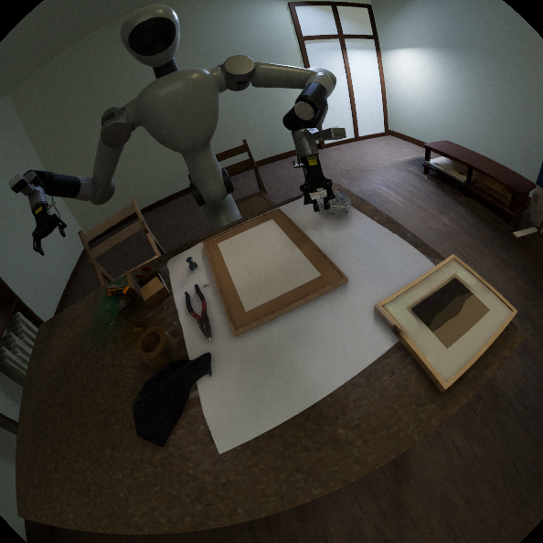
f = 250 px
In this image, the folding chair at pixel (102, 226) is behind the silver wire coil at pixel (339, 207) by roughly sixty centimetres.
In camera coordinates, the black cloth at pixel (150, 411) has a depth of forty-one centimetres.
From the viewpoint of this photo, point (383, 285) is fifty-one centimetres away.
